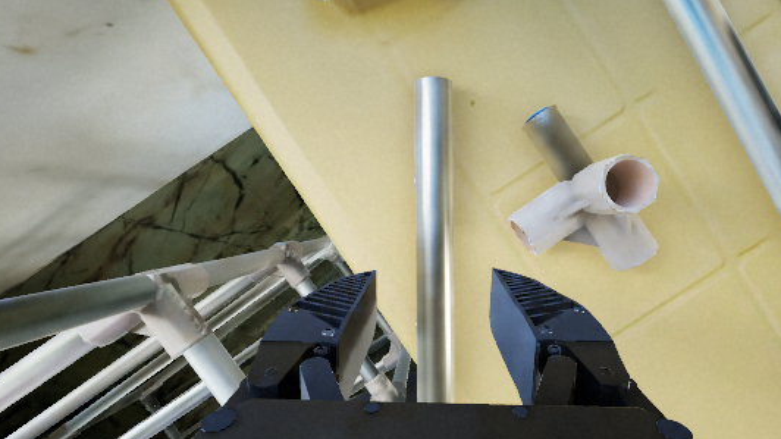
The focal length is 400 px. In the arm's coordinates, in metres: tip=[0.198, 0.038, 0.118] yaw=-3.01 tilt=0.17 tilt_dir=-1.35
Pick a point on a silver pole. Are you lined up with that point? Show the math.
Silver pole: at (429, 190)
Going straight down, the gripper lands at: (433, 278)
Offset right in the image ≈ -0.002 m
Offset up in the image ≈ 0.049 m
Image right, in the arm's axes = (cos(yaw), sin(yaw)) = (cos(-3.01), sin(-3.01)) = (-0.991, -0.131)
Image up, in the arm's axes = (-sin(yaw), cos(yaw)) = (0.131, -0.991)
Move = offset right · image right + offset up · image up = -0.002 · (-0.991, -0.131) + 0.049 · (0.131, -0.991) = (0.008, -0.048) m
New position = tip + move = (0.198, 0.038) + (0.008, -0.048) = (0.206, -0.010) m
Distance to move = √(0.008² + (-0.048)²) = 0.049 m
Lined up (within 0.02 m)? 0.049 ≥ 0.02, so no
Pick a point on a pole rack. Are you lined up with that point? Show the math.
Pole rack: at (150, 311)
Going straight down, the gripper lands at: (433, 278)
Offset right in the image ≈ -0.176 m
Offset up in the image ≈ -0.028 m
Image right, in the arm's axes = (cos(yaw), sin(yaw)) = (cos(-3.01), sin(-3.01)) = (-0.991, -0.131)
Image up, in the arm's axes = (-sin(yaw), cos(yaw)) = (0.131, -0.991)
Move = offset right · image right + offset up · image up = -0.176 · (-0.991, -0.131) + (-0.028) · (0.131, -0.991) = (0.171, 0.051) m
New position = tip + move = (0.198, 0.038) + (0.171, 0.051) = (0.369, 0.089) m
Distance to move = √(0.171² + 0.051²) = 0.178 m
Lined up (within 0.02 m)? 0.178 ≥ 0.02, so no
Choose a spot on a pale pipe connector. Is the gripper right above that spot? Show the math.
Pale pipe connector: at (596, 206)
Going straight down, the gripper lands at: (433, 278)
Offset right in the image ≈ 0.078 m
Offset up in the image ≈ 0.040 m
Image right, in the arm's axes = (cos(yaw), sin(yaw)) = (cos(-3.01), sin(-3.01)) = (-0.991, -0.131)
Image up, in the arm's axes = (-sin(yaw), cos(yaw)) = (0.131, -0.991)
Move = offset right · image right + offset up · image up = 0.078 · (-0.991, -0.131) + 0.040 · (0.131, -0.991) = (-0.072, -0.050) m
New position = tip + move = (0.198, 0.038) + (-0.072, -0.050) = (0.126, -0.012) m
Distance to move = √((-0.072)² + (-0.050)²) = 0.088 m
Lined up (within 0.02 m)? 0.088 ≥ 0.02, so no
